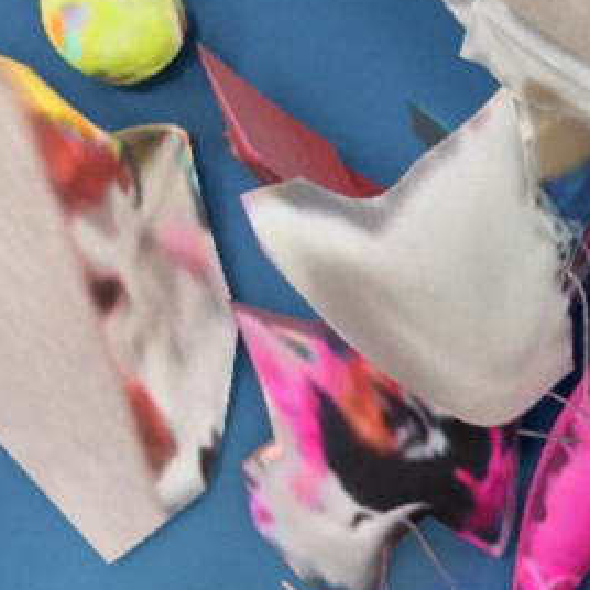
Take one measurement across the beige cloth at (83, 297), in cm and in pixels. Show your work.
Physical size ≈ 21.9 cm
Edge pixels: (32, 70), (138, 543)
Size in pixels = √((138 − 32)² + (543 − 70)²) = 485 px
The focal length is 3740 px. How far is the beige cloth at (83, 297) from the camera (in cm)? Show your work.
Distance = focal length × physical size ÷ size in pixels = 3740 × 21.9 ÷ 485 = 168.9 cm
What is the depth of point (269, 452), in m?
1.678
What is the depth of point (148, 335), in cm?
169.0
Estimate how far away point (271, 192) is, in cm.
161.6
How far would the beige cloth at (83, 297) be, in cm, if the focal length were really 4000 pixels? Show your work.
Distance = focal length × physical size ÷ size in pixels = 4000 × 21.9 ÷ 485 = 180.6 cm
